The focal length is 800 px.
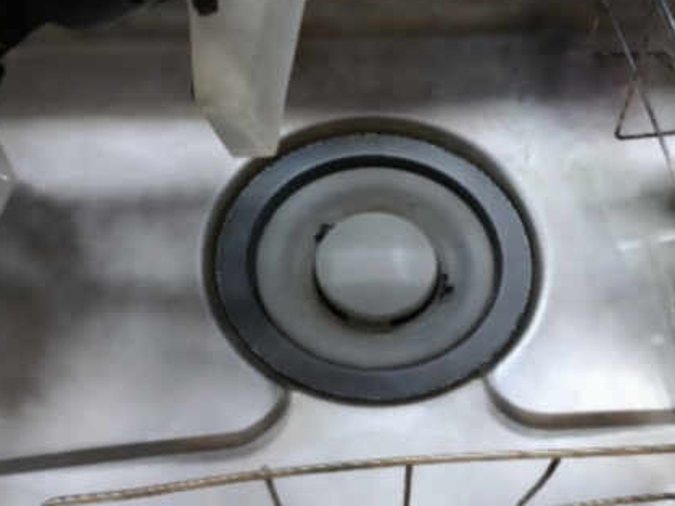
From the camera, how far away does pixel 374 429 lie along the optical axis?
412 millimetres

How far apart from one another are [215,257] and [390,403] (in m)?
0.138

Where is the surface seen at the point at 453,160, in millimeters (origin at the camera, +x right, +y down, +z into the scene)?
(75, -60, 513)

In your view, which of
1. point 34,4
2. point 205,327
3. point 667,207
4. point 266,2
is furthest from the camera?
point 667,207

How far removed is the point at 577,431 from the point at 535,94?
0.231 m

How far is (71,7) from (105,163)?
0.174 metres

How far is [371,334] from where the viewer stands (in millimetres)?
473

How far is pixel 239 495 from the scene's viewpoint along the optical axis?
39.2cm

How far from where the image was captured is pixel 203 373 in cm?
42.8

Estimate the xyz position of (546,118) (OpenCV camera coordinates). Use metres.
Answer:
(0.136, -0.088, 0.514)

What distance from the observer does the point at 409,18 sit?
1.789 feet

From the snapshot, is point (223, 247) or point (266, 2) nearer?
point (266, 2)

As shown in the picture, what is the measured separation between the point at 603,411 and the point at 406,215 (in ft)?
0.595

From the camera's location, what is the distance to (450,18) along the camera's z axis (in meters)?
0.545

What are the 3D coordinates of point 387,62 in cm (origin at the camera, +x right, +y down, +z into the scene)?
(3.4, -12.7, 53.6)

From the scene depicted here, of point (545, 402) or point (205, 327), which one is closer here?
point (545, 402)

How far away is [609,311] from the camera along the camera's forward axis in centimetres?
43.9

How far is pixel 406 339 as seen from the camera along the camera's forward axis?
18.39 inches

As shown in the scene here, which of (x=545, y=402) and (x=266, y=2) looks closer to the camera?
(x=266, y=2)

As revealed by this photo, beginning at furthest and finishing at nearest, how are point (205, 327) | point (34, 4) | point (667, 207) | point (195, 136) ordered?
1. point (195, 136)
2. point (667, 207)
3. point (205, 327)
4. point (34, 4)

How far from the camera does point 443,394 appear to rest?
42.3cm

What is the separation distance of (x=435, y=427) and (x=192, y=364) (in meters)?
0.132

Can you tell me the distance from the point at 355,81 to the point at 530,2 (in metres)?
0.135
